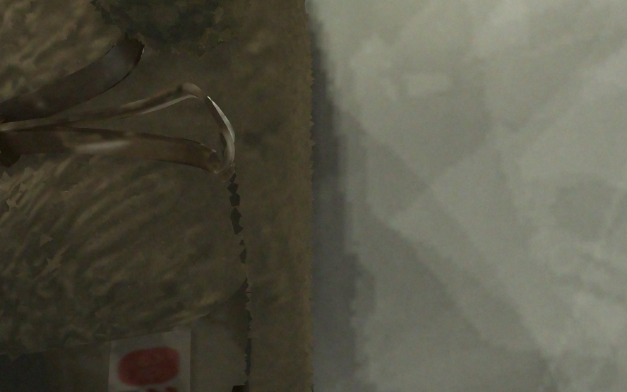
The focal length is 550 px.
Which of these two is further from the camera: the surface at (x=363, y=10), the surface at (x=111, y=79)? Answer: surface at (x=363, y=10)
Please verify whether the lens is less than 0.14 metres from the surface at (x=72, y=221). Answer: Yes
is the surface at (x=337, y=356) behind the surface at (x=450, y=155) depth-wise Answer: Yes
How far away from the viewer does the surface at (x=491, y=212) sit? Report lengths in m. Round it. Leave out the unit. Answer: 0.19
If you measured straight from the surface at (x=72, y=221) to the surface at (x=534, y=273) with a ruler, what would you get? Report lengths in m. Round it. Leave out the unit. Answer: 0.16
